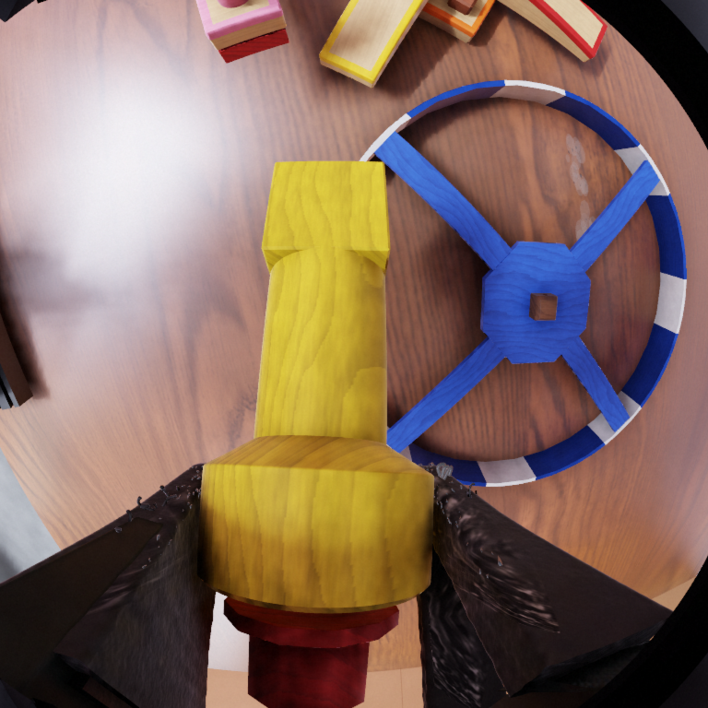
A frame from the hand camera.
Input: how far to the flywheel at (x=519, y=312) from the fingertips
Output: 163 mm.
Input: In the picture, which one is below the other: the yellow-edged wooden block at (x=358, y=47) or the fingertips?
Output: The fingertips.
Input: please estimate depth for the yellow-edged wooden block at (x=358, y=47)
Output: 153 mm.
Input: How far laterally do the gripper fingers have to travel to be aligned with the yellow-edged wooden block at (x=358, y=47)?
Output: Right 20 mm.
